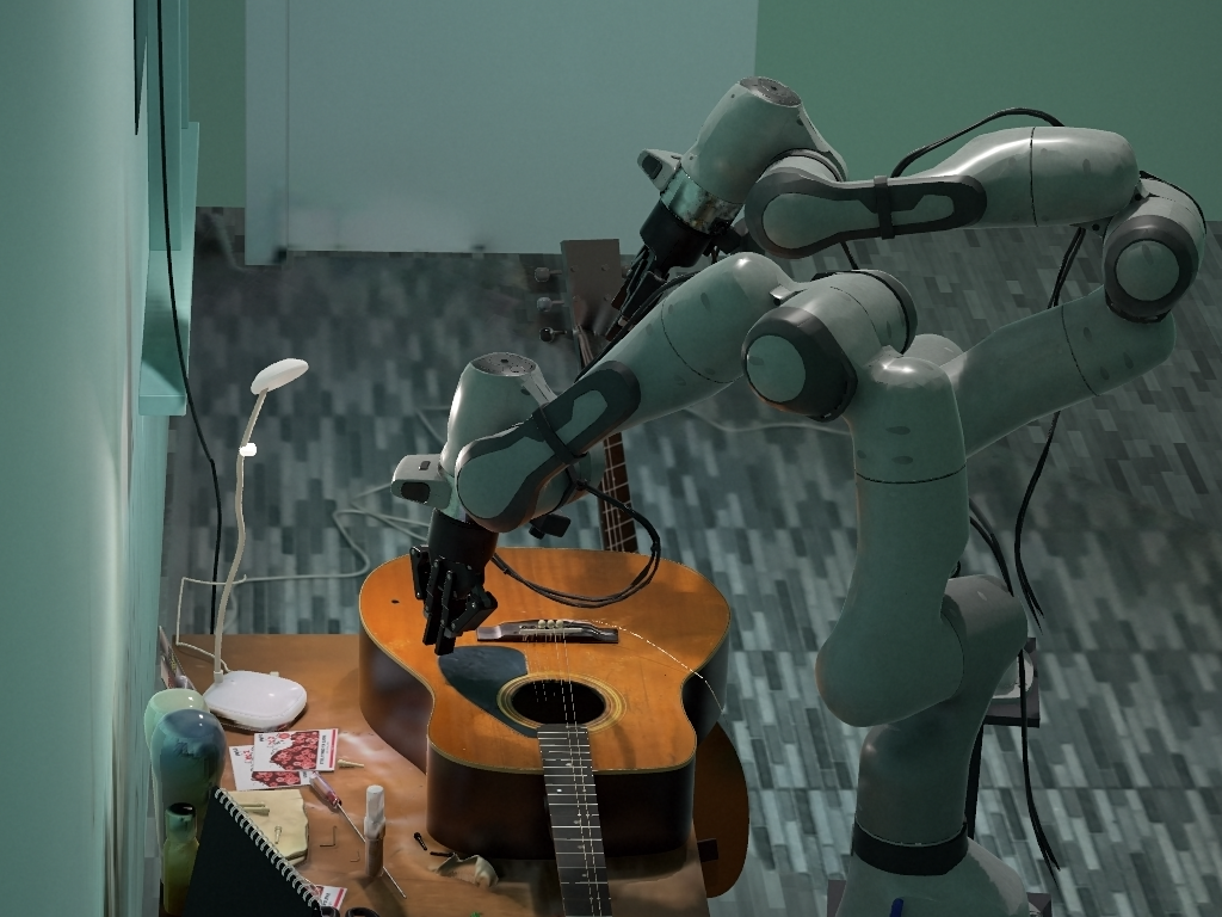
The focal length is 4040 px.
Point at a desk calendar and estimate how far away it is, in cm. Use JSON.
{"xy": [242, 857], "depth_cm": 399.0}
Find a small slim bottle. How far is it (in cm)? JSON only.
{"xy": [376, 792], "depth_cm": 420.8}
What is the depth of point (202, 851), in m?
4.069
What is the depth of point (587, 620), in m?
4.558
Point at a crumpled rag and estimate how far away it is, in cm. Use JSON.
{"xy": [470, 868], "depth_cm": 424.8}
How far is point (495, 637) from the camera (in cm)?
449.8
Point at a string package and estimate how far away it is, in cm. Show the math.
Pixel: (297, 744)
Opposite edges: (254, 751), (336, 749)
Span in the image = sqrt((336 - 254)^2 + (751 - 749)^2) = 82 px
Actual span: about 9.1 cm
Depth = focal length * actual span / span in the image = 4040 * 9.1 / 82 = 448.3 cm
